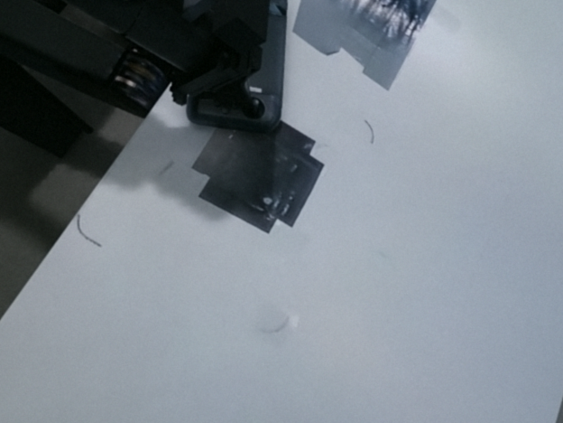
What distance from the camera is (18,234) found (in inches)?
40.52

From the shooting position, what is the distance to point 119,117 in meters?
1.124

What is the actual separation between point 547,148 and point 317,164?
0.437 meters

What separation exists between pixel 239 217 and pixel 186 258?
0.271ft

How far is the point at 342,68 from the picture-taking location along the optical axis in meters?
0.445

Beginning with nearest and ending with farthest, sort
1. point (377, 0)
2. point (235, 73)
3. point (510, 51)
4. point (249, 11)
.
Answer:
point (249, 11), point (235, 73), point (377, 0), point (510, 51)

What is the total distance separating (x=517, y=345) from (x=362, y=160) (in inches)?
15.31

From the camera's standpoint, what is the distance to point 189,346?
0.365 meters

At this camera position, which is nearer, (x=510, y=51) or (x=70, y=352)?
(x=70, y=352)

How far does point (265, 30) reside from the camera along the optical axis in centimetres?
20.1

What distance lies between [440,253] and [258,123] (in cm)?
33.2

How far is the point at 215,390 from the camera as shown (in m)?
0.363

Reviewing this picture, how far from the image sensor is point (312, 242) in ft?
1.329

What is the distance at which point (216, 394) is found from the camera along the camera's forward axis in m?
0.363

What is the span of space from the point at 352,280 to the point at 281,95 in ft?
0.906

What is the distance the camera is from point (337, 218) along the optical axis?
0.415 metres

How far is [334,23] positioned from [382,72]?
104 mm

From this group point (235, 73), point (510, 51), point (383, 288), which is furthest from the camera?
point (510, 51)

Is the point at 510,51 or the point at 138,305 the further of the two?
the point at 510,51

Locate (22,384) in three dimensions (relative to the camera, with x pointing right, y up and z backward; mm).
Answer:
(-276, -185, -336)

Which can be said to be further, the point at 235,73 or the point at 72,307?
the point at 72,307

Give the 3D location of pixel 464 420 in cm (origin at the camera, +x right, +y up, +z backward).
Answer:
(27.2, -31.0, -40.9)

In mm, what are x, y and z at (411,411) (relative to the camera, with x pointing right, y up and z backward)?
(186, -284, -398)
